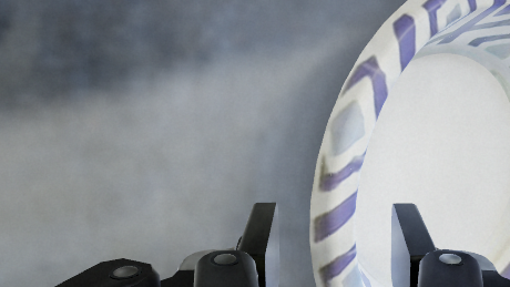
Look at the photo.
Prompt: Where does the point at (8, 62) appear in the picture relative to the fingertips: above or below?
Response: Above

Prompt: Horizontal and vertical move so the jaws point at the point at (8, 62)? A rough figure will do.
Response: 9cm to the left and 5cm up

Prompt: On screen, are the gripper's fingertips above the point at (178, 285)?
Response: Yes

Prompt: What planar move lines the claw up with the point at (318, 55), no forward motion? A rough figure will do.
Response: 0cm to the left and 4cm up

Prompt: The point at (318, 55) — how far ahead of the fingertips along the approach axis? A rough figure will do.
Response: About 6cm

